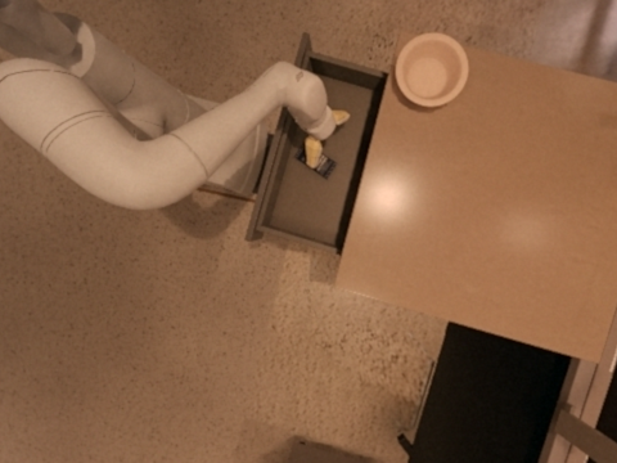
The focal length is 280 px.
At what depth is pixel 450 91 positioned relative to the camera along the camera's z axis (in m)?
0.605

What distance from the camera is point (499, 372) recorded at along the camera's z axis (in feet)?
3.243

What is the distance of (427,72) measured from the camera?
0.643 meters

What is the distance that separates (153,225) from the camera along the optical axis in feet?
5.624

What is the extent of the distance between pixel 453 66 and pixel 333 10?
123.1cm

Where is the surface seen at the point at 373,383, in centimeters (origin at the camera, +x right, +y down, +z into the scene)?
(38.0, 86.8, 158.6)

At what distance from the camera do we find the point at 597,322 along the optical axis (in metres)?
0.618

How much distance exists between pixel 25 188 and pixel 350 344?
208.7cm

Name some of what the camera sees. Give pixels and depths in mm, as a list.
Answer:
- bowl (433, 80): 642 mm

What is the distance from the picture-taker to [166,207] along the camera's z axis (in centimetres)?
169.9

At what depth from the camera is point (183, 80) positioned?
165.2 centimetres

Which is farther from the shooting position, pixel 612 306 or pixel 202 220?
pixel 202 220

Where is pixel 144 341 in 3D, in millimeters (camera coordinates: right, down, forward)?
(-943, 644, 1755)

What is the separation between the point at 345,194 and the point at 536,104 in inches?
20.71

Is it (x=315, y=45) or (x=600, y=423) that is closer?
(x=600, y=423)

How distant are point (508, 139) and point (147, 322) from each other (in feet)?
6.369

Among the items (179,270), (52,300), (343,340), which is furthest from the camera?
(52,300)

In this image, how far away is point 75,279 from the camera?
179.3 cm
